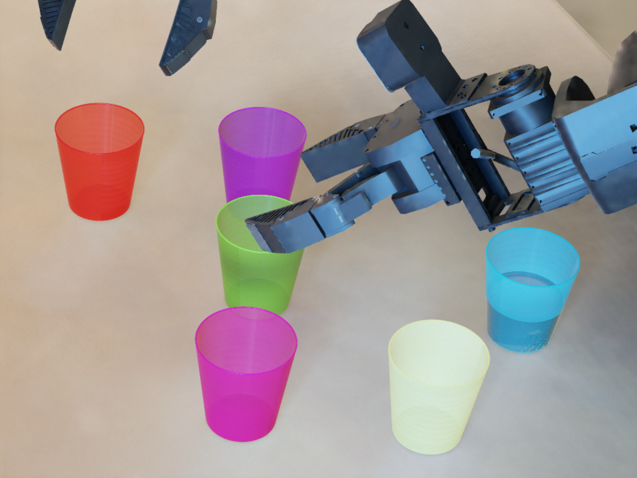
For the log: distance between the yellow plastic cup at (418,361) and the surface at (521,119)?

0.26 m.

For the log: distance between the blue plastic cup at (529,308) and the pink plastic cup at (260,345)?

0.22 m.

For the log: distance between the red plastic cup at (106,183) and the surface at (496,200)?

0.39 m.

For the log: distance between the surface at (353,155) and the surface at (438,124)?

0.16 m.

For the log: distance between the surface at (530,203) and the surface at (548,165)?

0.05 m.

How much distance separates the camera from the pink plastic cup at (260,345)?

1.38 m.

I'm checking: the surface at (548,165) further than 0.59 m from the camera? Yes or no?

Yes.

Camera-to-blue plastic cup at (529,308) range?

1.43 m.

